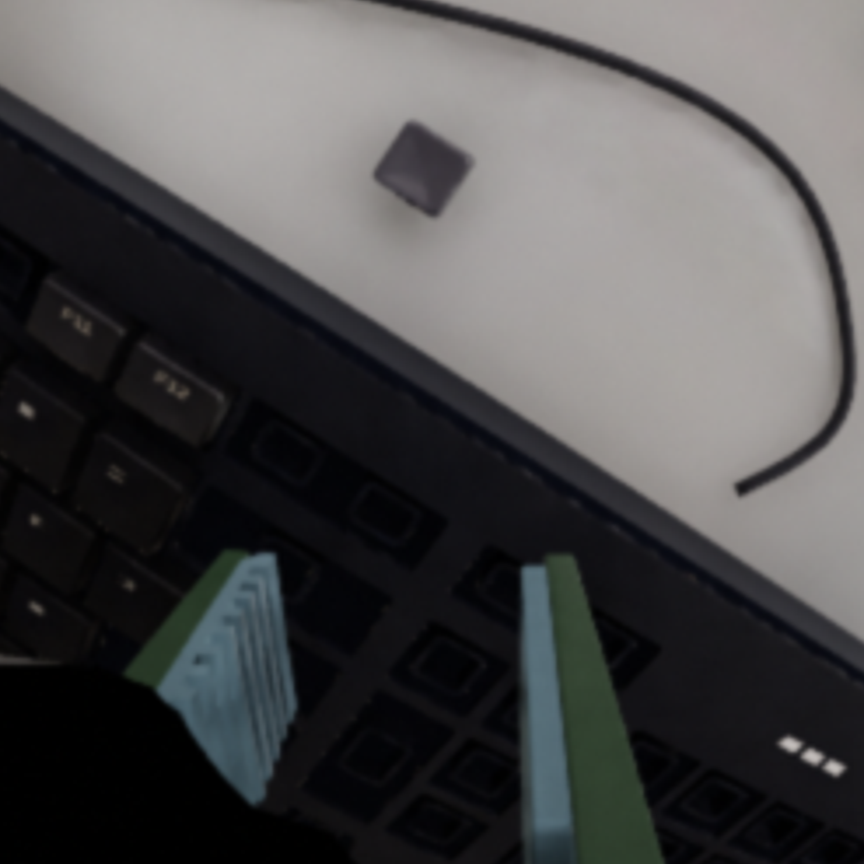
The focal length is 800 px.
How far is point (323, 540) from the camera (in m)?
0.13
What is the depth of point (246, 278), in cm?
11.3
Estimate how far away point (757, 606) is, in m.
0.13
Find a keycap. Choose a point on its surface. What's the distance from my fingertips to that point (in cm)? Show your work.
Where the fingertips would meet: pixel (397, 639), depth: about 10.2 cm
Keycap: pixel (411, 159), depth: about 11.9 cm
Ahead = object depth - fingertip depth = 11.9 - 10.2 = 1.7 cm
Right of the fingertips: about -0.1 cm
Down from the fingertips: about -7.0 cm
Distance = sqrt(ahead^2 + right^2 + down^2) = sqrt(1.7^2 + (-0.1)^2 + (-7.0)^2) = 7.2 cm
